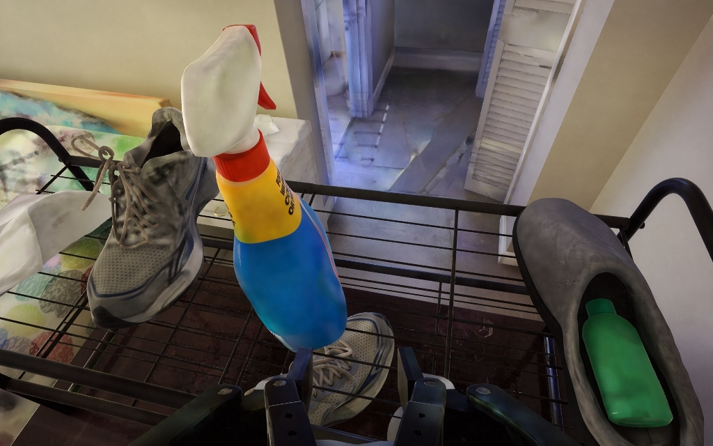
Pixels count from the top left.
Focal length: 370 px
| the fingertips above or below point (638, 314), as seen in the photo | Below. |
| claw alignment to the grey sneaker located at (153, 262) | 0.208 m to the left, 0.022 m up. |
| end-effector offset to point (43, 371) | 0.302 m to the left, 0.079 m down, 0.168 m forward. |
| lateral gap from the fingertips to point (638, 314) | 0.237 m to the right. |
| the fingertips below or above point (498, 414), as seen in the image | Above. |
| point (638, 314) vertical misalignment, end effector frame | 0.010 m down. |
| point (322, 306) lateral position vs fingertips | 0.027 m to the left. |
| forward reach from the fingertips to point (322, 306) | 0.113 m. |
